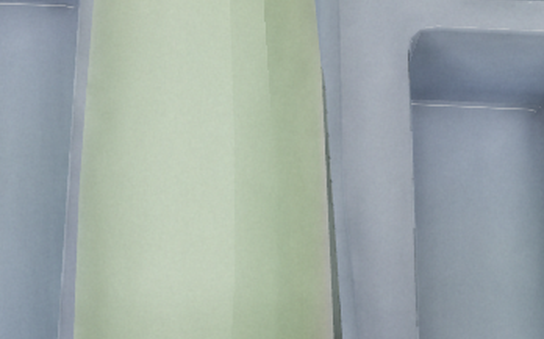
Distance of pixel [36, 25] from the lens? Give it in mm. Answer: ~251 mm.
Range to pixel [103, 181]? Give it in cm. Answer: ~10.1 cm.
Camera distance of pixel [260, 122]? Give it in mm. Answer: ~97 mm.
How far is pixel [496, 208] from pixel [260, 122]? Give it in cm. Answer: ~15.9 cm.
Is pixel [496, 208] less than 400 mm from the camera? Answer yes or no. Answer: Yes.
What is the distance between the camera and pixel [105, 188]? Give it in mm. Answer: ~100 mm.
